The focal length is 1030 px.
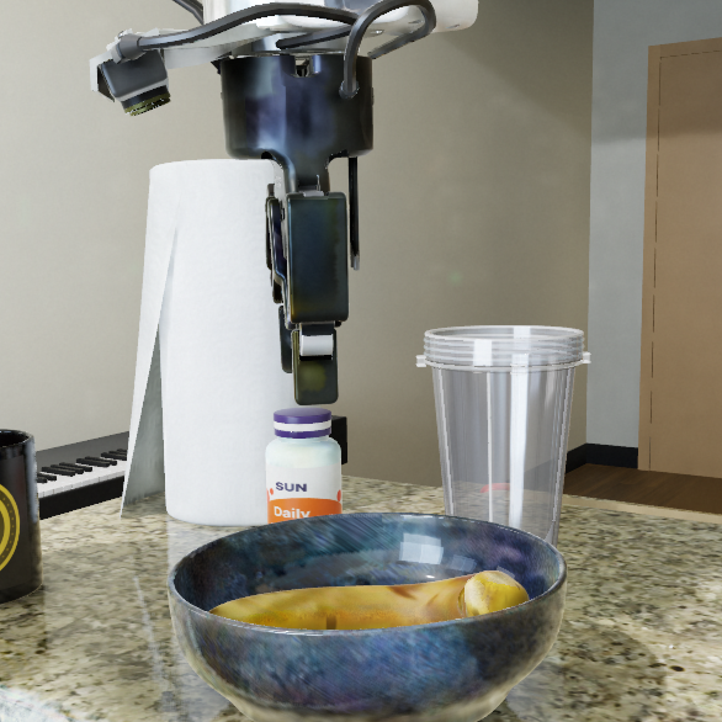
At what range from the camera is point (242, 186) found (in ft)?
2.490

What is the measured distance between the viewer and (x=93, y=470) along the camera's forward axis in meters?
2.119

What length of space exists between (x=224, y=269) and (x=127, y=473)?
0.615 feet

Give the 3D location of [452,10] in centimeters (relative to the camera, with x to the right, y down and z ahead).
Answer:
(4.1, -15.5, 46.2)

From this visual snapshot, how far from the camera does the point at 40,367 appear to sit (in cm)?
240.5

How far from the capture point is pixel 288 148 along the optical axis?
1.593 ft

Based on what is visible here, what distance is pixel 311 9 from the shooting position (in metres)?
0.408

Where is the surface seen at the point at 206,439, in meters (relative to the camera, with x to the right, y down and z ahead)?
(-0.118, 0.060, 0.783)

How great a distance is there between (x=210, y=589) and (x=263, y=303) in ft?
0.971

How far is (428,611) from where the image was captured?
0.503m

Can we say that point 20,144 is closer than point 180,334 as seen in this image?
No

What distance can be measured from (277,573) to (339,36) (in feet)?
0.924

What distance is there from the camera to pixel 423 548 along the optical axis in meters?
0.571

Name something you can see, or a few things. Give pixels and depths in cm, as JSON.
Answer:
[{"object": "clear plastic container", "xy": [520, 455], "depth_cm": 61.5}, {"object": "dark bowl", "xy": [470, 684], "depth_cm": 41.1}]

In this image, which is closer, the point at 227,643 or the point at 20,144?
the point at 227,643

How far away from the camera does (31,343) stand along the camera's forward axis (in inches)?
93.72

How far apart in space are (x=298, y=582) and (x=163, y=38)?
0.301m

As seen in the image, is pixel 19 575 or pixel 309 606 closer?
pixel 309 606
